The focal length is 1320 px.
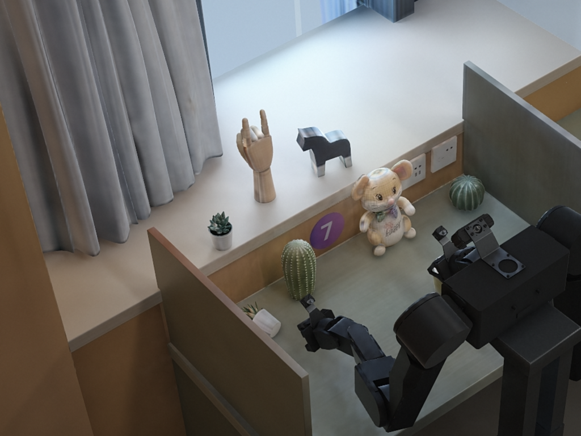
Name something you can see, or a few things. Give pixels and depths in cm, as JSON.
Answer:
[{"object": "small potted succulent", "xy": [220, 222], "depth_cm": 336.3}, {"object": "cream plush mouse toy", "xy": [378, 188], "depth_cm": 353.5}, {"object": "wooden hand model", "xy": [253, 140], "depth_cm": 340.2}]

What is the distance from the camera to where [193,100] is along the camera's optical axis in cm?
347.7

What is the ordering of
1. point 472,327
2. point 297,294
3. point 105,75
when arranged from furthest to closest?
point 297,294, point 105,75, point 472,327

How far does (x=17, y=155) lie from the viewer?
10.552 feet

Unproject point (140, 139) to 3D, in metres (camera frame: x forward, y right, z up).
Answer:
(3.374, -0.381, 0.200)

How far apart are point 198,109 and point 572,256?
118.1 centimetres

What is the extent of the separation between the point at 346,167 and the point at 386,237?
0.220 meters

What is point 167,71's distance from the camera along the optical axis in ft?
10.966

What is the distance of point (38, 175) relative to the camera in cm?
326.2

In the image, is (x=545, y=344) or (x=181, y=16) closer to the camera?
(x=545, y=344)

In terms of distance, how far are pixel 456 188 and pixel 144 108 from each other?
94.2 cm

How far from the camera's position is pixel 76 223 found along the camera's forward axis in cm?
334.4

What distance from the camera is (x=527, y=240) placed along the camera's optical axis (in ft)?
9.109

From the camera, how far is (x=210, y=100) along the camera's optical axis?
3.527 m

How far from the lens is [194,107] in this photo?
11.458 ft

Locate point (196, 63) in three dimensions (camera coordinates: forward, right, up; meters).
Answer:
(3.441, -0.244, 0.400)

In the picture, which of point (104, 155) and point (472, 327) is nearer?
point (472, 327)

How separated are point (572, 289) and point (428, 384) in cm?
38.6
